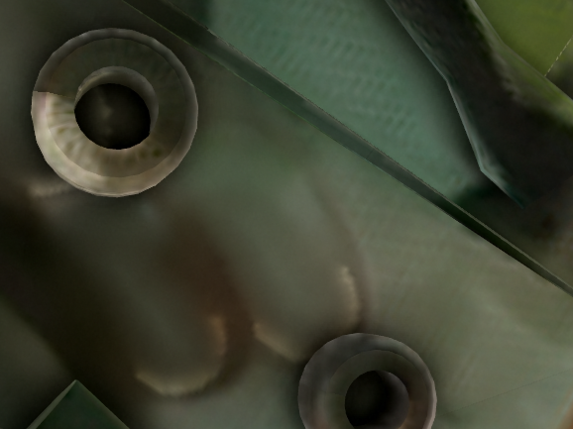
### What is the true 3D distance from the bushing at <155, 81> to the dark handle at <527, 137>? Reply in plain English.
About 6.1 cm apart.

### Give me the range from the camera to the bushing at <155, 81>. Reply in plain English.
The depth is 18.5 cm.

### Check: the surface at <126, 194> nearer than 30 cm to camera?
Yes

